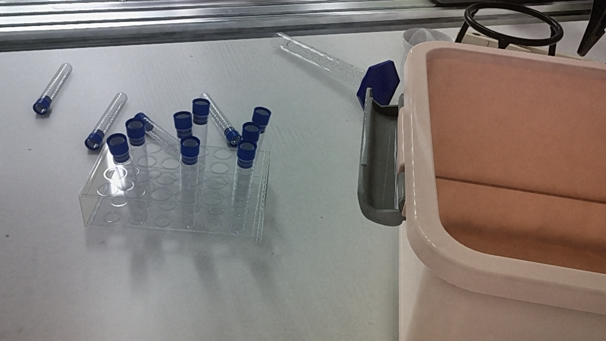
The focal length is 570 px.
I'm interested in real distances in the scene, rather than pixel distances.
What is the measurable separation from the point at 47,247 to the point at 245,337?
0.159 metres

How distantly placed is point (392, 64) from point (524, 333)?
0.363 metres

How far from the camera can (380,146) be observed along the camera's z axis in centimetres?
33.5

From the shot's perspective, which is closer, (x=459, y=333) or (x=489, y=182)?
(x=459, y=333)

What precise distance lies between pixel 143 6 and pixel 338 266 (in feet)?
1.510

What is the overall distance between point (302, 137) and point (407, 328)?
271mm

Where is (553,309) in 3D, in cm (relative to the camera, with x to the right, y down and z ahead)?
(10.6, 5.9, 24.3)

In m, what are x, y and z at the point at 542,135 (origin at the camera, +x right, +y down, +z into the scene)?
(0.171, -0.025, 0.408)

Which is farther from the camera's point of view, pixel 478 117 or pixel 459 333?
pixel 478 117

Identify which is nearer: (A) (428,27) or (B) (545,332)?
(B) (545,332)

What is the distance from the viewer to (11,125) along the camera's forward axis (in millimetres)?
513

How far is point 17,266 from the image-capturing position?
0.388 m

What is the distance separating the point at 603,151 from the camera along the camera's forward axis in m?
0.409

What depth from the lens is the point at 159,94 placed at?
22.71 inches

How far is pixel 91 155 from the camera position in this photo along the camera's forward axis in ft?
1.606

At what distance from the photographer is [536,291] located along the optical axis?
0.223 metres

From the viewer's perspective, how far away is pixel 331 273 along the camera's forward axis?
40.9cm
